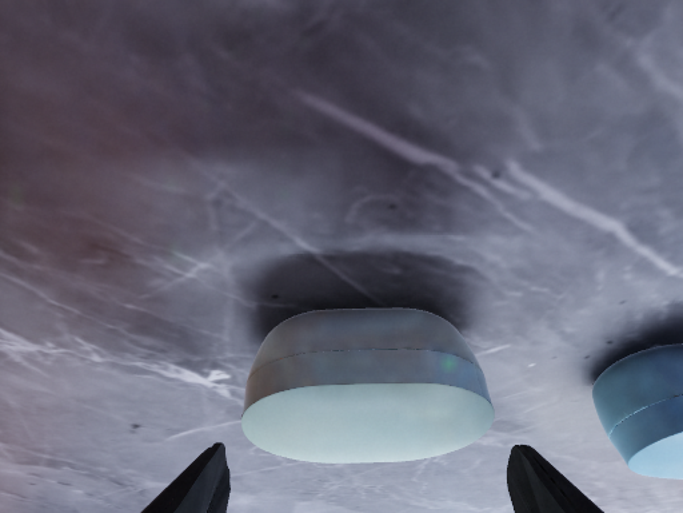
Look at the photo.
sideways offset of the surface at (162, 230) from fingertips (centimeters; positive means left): +4.5
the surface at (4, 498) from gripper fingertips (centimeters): 23.2
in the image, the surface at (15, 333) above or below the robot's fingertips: above
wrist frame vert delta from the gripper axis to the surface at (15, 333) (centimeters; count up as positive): +3.0
